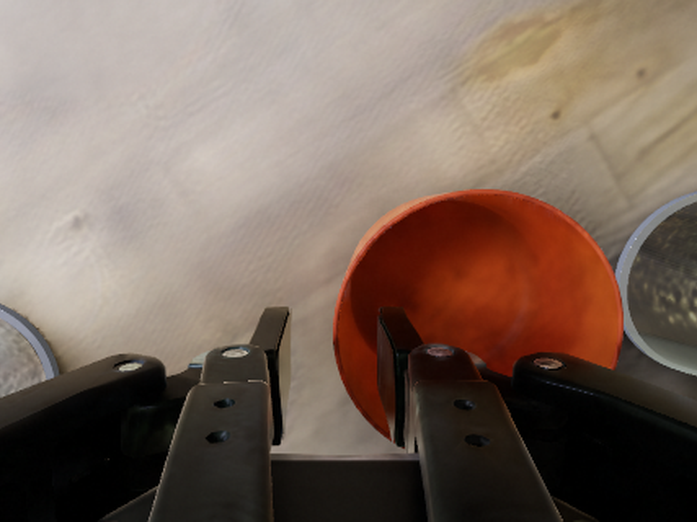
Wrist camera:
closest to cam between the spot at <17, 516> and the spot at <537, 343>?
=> the spot at <17, 516>
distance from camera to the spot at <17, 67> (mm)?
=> around 167 mm
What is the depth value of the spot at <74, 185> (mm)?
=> around 174 mm
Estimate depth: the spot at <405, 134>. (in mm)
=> around 173 mm
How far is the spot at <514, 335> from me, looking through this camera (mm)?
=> around 181 mm
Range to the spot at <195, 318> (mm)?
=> around 182 mm
